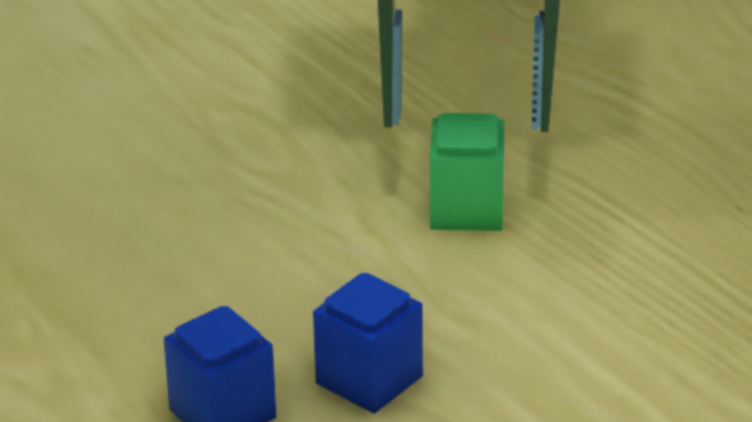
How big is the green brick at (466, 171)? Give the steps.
Actual span ≈ 5.2 cm
Endpoints: (466, 113), (466, 230)
Span in pixels = 230 - 113 = 117 px
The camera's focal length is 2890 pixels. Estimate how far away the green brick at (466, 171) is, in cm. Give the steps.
Distance from the camera = focal length × actual span / span in pixels = 2890 × 5.2 / 117 = 128.4 cm
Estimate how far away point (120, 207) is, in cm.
130.9
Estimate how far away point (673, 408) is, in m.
1.182
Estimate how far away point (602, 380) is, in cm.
119.8
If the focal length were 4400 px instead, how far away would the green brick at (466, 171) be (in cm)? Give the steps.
Distance from the camera = focal length × actual span / span in pixels = 4400 × 5.2 / 117 = 195.6 cm
